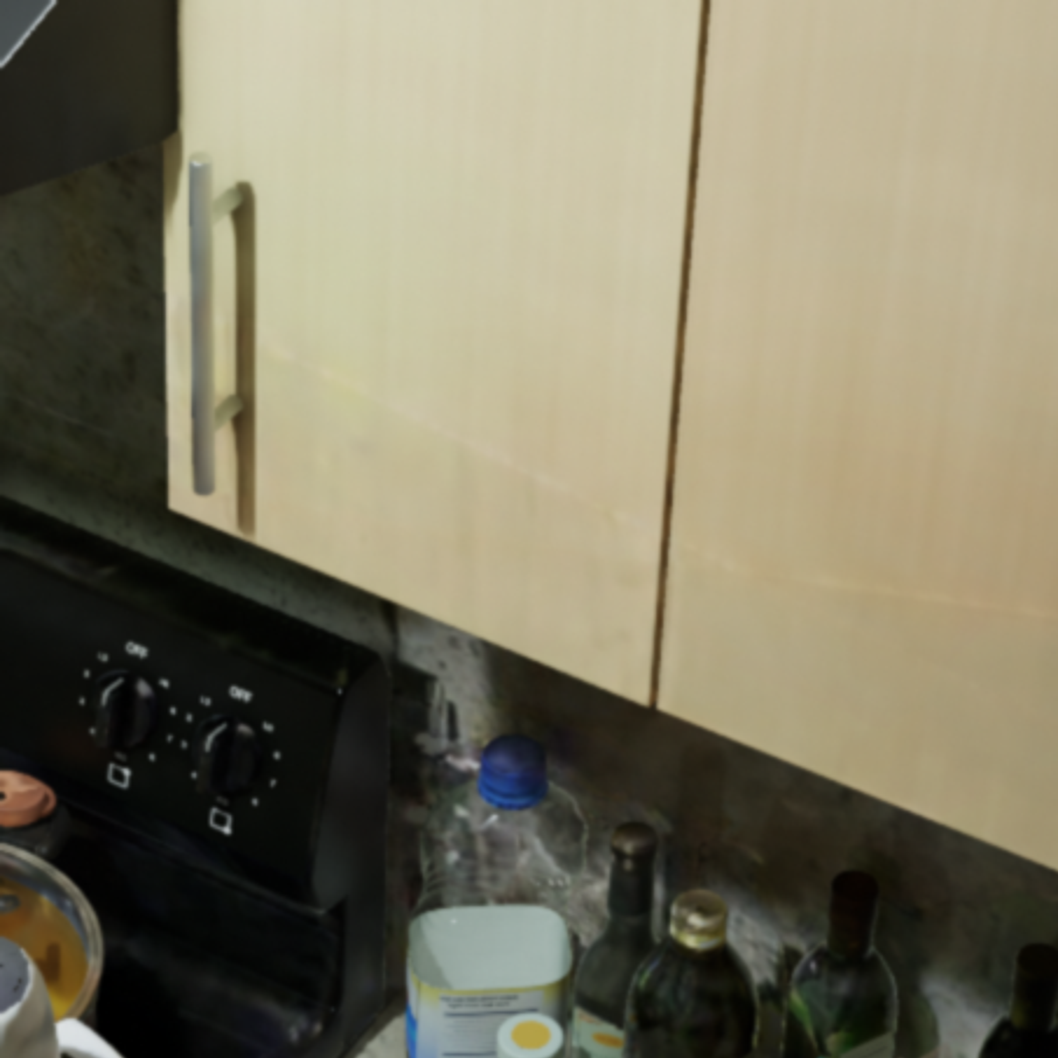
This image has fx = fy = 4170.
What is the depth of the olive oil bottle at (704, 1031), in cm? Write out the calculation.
Real span ~ 8.2 cm
Edges: (623, 1026), (756, 1035)
Span in pixels = sqrt((756 - 623)**2 + (1035 - 1026)**2) = 133 px
Distance from the camera = focal length * real span / span in pixels = 4170 * 8.2 / 133 = 257.1 cm
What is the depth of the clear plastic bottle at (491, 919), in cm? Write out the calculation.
Real span ~ 10.4 cm
Edges: (411, 911), (569, 928)
Span in pixels = sqrt((569 - 411)**2 + (928 - 911)**2) = 159 px
Distance from the camera = focal length * real span / span in pixels = 4170 * 10.4 / 159 = 272.8 cm
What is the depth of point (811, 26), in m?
1.87
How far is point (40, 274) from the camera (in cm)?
263.6
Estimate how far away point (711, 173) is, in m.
1.94
